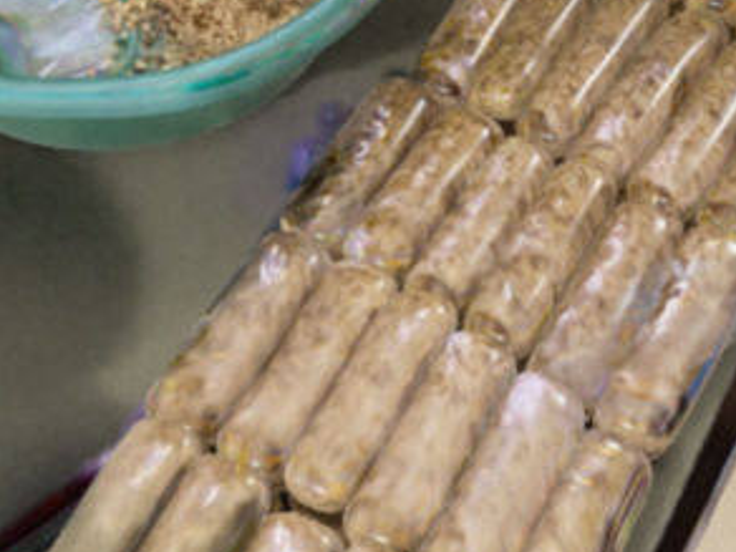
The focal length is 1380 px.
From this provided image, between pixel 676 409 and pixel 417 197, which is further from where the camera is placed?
pixel 417 197

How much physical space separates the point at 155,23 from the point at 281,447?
1.316 ft

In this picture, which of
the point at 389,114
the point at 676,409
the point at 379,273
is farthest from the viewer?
the point at 389,114

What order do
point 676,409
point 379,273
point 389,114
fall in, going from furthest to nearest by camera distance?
point 389,114 > point 379,273 > point 676,409

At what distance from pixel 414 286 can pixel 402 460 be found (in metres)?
0.119

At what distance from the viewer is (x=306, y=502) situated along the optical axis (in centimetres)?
81.2

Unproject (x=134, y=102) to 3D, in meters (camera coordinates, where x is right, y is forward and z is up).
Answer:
(-0.141, 0.830, 0.105)

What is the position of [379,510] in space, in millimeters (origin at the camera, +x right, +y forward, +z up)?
(6, 792, -134)

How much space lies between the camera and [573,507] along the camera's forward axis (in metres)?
0.790

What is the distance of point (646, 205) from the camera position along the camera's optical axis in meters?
0.890

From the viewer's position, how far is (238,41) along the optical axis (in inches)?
41.14

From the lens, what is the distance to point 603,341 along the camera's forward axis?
84.0 cm

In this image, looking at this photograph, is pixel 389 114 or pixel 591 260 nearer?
pixel 591 260

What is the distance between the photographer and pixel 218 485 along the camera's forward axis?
2.653 ft

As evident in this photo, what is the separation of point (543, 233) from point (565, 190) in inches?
1.42

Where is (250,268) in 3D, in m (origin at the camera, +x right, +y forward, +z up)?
(-0.075, 0.886, 0.005)

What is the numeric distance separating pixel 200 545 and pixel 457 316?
213 millimetres

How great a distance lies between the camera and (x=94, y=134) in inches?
37.40

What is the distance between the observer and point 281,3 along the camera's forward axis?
3.462ft

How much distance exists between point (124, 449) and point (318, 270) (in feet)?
0.552

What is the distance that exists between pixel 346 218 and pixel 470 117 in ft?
0.366

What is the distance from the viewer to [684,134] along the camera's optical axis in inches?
35.77

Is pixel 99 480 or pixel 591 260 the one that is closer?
pixel 99 480
